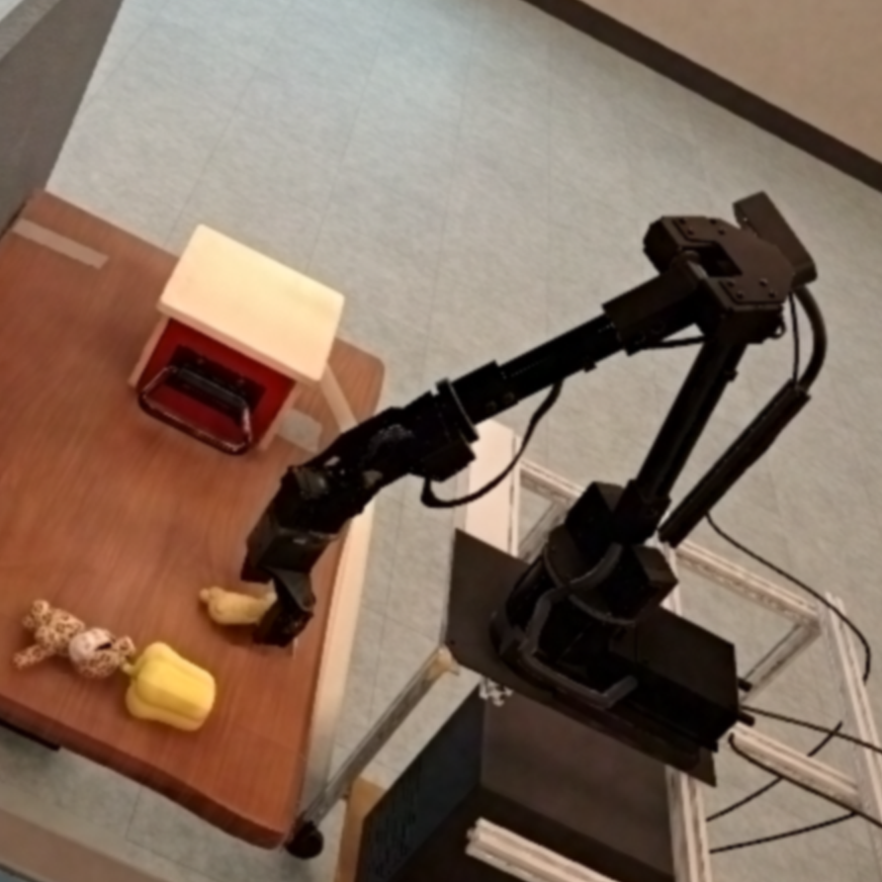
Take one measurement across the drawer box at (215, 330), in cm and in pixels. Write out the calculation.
Physical size ≈ 15.1 cm
Edge pixels: (158, 301), (319, 382)
Apparent size = √((319 − 158)² + (382 − 301)²) = 180 px
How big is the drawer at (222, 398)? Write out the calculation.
Physical size ≈ 11.6 cm
Edge pixels: (149, 360), (268, 422)
Apparent size = √((268 − 149)² + (422 − 360)²) = 134 px
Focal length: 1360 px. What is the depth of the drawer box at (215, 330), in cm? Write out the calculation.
Distance = focal length × physical size / apparent size = 1360 × 15.1 / 180 = 114.1 cm
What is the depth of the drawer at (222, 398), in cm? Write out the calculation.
Distance = focal length × physical size / apparent size = 1360 × 11.6 / 134 = 117.7 cm
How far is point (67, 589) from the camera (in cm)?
98.7
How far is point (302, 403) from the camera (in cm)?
128.9
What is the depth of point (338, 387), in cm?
133.6
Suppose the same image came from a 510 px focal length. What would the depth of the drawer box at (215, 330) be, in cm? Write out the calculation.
Distance = focal length × physical size / apparent size = 510 × 15.1 / 180 = 42.8 cm
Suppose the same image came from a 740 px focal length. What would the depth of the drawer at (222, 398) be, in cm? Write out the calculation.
Distance = focal length × physical size / apparent size = 740 × 11.6 / 134 = 64.1 cm
